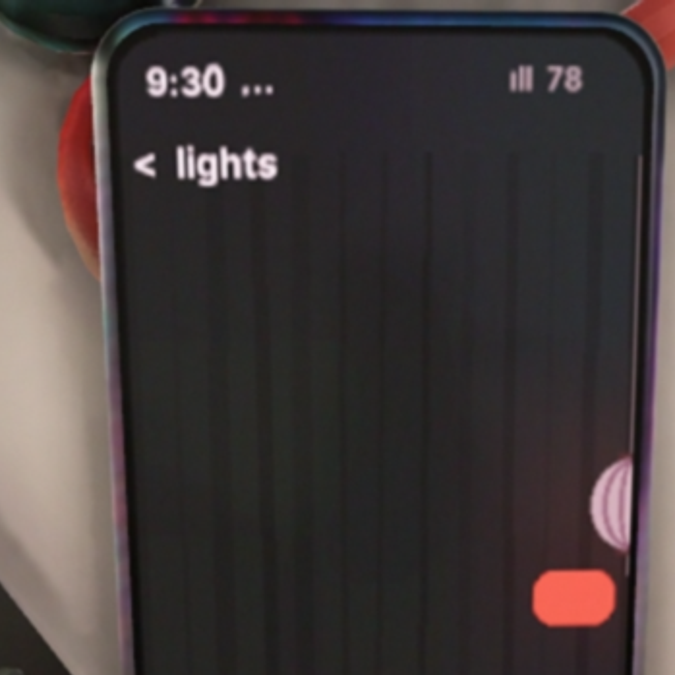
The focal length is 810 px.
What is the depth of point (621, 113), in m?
0.101
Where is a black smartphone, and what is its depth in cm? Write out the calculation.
Position in the image: (453, 308)
Endpoints: (108, 421), (655, 421)
Apparent span = 655 - 108 = 547 px
Physical span ≈ 7.1 cm
Depth = focal length * physical span / apparent span = 810 * 7.1 / 547 = 10.5 cm
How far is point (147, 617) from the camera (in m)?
0.107
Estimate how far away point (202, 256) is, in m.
0.102
